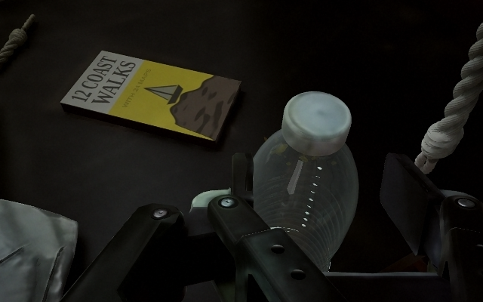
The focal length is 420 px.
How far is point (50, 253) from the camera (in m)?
0.322
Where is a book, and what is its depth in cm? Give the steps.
Pixel: (92, 96)
Opposite edges: (79, 78), (230, 115)
Span in the image = √((230 − 79)² + (115 − 78)²) = 155 px
Real span ≈ 17.6 cm
Depth = focal length × real span / span in the image = 420 × 17.6 / 155 = 47.7 cm
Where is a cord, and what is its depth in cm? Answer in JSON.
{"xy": [15, 39], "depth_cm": 51.2}
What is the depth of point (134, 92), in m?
0.456
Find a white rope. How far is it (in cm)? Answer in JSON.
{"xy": [442, 138], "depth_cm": 22.9}
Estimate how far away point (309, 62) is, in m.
0.515
